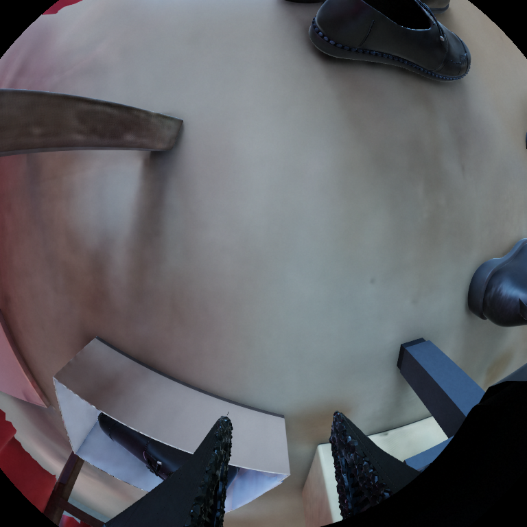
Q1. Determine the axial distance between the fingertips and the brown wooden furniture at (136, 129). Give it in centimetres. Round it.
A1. About 10 centimetres

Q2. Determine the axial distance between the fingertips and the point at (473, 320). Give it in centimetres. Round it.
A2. About 15 centimetres

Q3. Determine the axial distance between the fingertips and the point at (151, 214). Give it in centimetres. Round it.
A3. About 15 centimetres

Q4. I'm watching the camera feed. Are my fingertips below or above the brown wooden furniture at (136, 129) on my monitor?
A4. Below

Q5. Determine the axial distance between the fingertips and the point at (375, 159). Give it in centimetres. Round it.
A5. About 16 centimetres

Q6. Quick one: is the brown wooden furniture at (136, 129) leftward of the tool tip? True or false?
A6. True

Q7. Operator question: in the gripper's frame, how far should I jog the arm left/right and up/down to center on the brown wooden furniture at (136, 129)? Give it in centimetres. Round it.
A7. Left 11 centimetres, then up 16 centimetres

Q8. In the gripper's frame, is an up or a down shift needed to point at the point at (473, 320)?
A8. Down

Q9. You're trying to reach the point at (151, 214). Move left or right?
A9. Left

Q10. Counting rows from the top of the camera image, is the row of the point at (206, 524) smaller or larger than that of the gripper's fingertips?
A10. Larger

